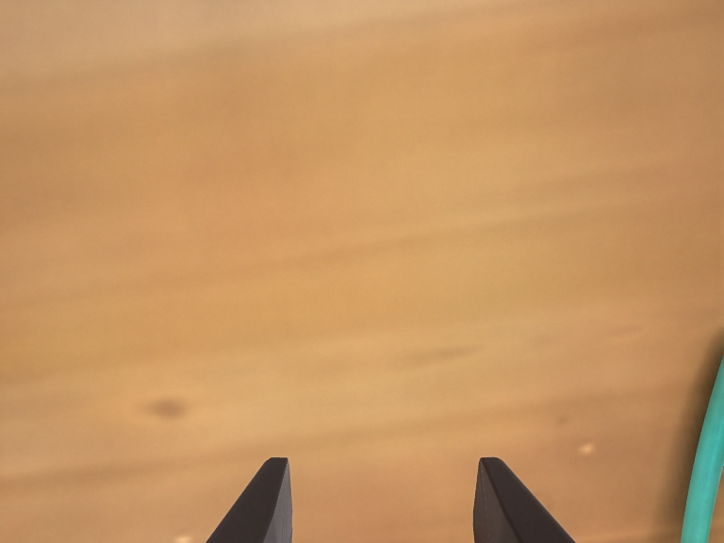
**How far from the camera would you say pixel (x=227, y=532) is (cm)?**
approximately 7.8 cm

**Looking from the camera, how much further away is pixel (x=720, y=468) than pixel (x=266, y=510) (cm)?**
approximately 7.8 cm

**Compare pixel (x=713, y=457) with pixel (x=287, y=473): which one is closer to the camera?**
pixel (x=287, y=473)

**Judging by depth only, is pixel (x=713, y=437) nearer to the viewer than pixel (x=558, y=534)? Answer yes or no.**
no

